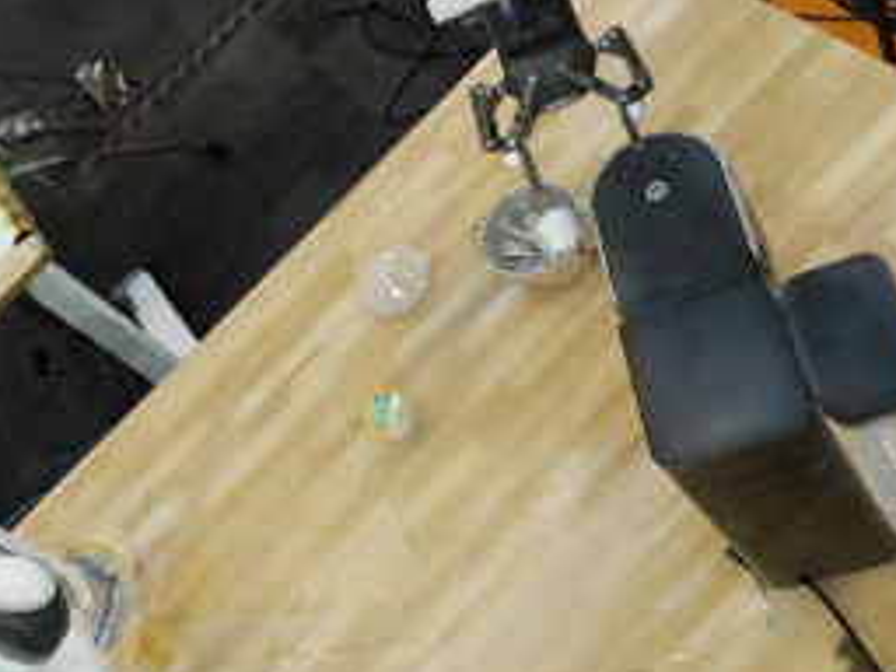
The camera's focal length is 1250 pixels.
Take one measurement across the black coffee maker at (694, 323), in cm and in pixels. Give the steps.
Actual size ≈ 40.2 cm
Edge pixels: (591, 186), (879, 566)
Size in pixels = sqrt((879 - 591)^2 + (566 - 186)^2) = 477 px
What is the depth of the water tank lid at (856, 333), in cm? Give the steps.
Actual size ≈ 12.0 cm
Edge pixels: (831, 263), (886, 415)
Size in pixels = sqrt((886 - 831)^2 + (415 - 263)^2) = 162 px
Depth = focal length * actual size / size in pixels = 1250 * 12.0 / 162 = 92.6 cm
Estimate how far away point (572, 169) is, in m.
1.478
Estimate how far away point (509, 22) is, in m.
1.047
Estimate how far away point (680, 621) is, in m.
1.143
